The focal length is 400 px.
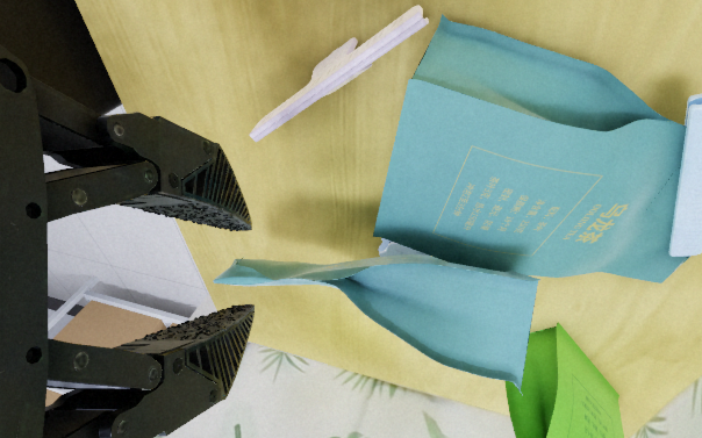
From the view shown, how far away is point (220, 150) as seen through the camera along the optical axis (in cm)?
16.5

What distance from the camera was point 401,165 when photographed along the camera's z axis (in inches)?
9.73

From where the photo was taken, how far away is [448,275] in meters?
0.248

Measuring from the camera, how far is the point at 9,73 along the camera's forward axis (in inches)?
2.86

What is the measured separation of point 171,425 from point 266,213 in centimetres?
32.0

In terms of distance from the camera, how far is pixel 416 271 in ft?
0.825

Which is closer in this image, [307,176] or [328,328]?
[307,176]

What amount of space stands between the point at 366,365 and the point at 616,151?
0.468 metres

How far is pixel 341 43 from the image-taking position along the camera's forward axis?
289 mm

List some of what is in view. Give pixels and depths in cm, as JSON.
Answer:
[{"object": "lilac bag clip", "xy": [331, 79], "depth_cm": 26.0}, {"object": "teal tea bag pouch", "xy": [450, 307], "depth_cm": 24.8}]

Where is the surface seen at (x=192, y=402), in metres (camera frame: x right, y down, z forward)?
(-0.052, 0.061, 0.132)

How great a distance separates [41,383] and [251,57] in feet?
0.962

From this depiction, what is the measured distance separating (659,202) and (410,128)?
17.3 centimetres

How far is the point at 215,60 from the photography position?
13.10 inches

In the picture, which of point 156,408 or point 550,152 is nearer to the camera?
point 156,408

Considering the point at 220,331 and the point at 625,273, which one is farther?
the point at 625,273

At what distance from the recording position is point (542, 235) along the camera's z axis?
25.9cm

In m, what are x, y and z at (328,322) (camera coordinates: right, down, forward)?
(-0.030, 0.140, 0.535)
